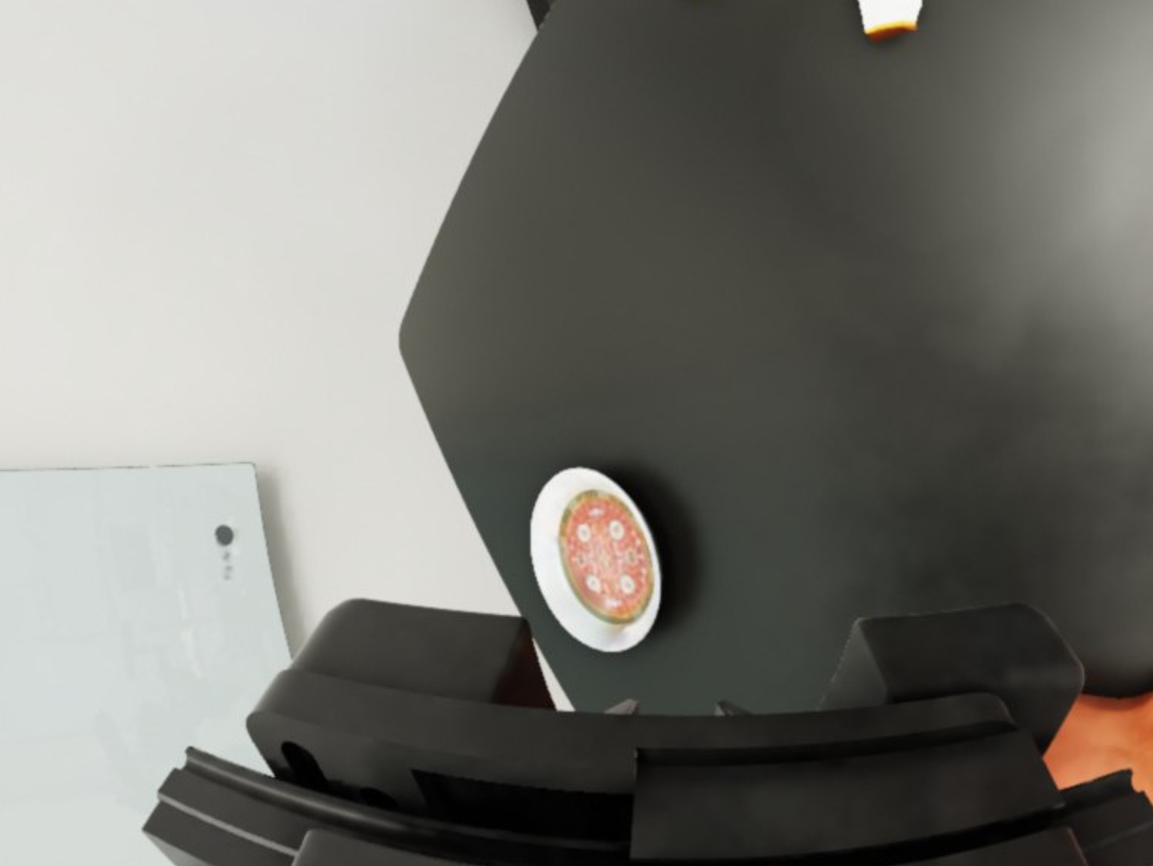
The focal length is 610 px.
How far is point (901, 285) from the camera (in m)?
0.18
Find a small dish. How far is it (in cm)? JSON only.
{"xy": [620, 585], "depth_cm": 26.6}
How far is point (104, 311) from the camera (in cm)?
50.5
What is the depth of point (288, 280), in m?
0.72
